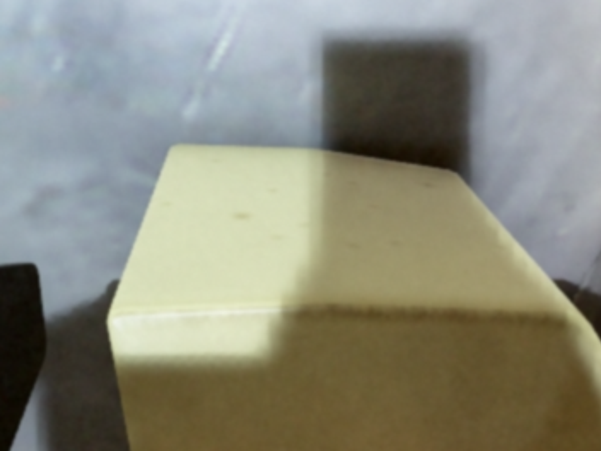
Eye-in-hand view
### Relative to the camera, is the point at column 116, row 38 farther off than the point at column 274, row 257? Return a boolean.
true

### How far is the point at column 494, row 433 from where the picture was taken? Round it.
7cm

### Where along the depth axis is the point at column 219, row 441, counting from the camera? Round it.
7cm

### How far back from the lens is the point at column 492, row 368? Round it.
7cm

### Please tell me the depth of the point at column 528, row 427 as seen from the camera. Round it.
7cm

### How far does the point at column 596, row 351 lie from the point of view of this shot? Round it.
7cm

